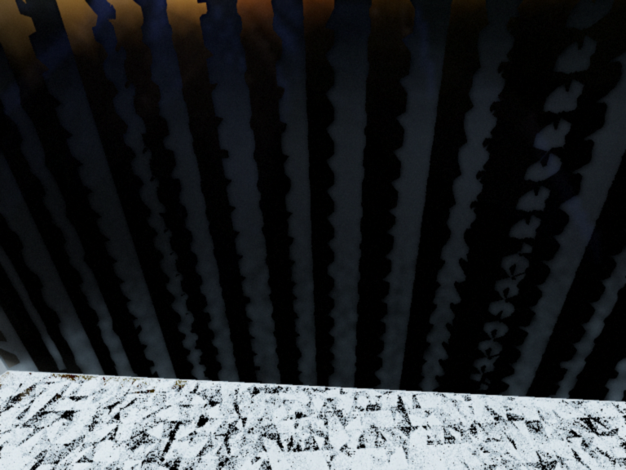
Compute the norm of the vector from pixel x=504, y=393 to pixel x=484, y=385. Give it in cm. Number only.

4.5

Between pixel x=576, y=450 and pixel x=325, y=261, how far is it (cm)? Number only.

48.4

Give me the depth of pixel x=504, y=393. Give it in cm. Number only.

41.7

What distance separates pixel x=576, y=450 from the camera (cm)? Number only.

33.9

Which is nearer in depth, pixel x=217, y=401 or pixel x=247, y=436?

pixel x=247, y=436

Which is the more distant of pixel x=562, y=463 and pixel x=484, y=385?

pixel x=484, y=385

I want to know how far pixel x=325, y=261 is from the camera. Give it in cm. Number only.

35.5

